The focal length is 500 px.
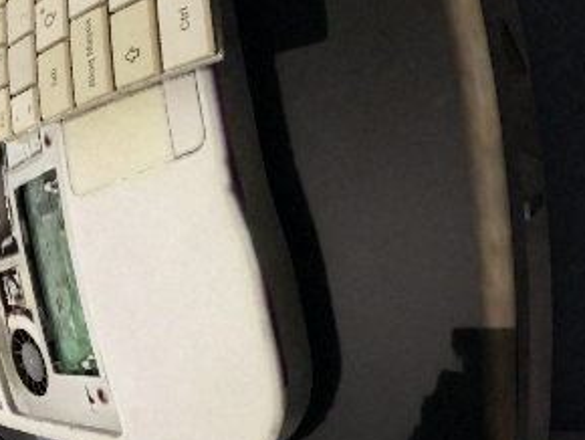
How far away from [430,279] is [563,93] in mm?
919

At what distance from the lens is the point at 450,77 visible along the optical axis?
0.110m

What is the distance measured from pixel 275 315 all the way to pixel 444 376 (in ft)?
0.150

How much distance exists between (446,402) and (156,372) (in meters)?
0.085

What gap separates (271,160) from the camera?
0.453ft

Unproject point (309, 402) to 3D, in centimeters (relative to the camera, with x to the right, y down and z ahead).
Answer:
(0.5, 5.4, 14.0)

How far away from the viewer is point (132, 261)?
142 mm

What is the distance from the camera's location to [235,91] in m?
0.129

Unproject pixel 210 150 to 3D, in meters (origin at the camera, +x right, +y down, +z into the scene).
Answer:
(-0.020, -0.018, 0.123)

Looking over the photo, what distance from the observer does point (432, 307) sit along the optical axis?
117mm

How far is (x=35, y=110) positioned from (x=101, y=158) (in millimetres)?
26

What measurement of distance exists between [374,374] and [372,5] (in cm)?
9.6

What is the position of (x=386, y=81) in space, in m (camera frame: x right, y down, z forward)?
(0.023, -0.034, 0.118)

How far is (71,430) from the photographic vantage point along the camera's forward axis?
17.4 cm

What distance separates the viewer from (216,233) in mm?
124

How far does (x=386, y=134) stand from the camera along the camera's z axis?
0.120 meters

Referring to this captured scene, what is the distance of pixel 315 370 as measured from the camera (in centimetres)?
13.7
